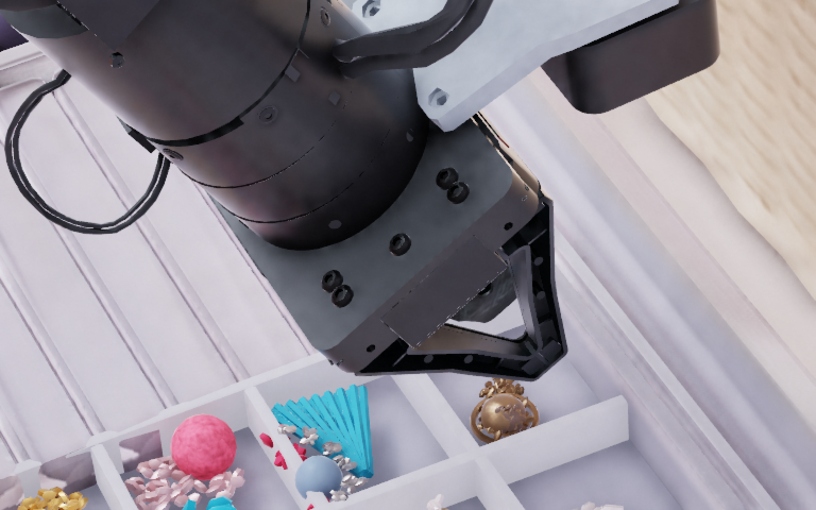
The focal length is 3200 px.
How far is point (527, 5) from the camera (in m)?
0.786
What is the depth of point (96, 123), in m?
0.976
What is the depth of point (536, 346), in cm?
86.0
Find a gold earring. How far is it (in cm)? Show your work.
Location: (505, 419)
Endpoints: (469, 418), (527, 397)
Apparent size = sqrt((527 - 469)**2 + (418 - 397)**2) = 62 px
Physical size ~ 1.7 cm
Distance from the camera = focal length * physical size / apparent size = 3200 * 1.7 / 62 = 87.7 cm
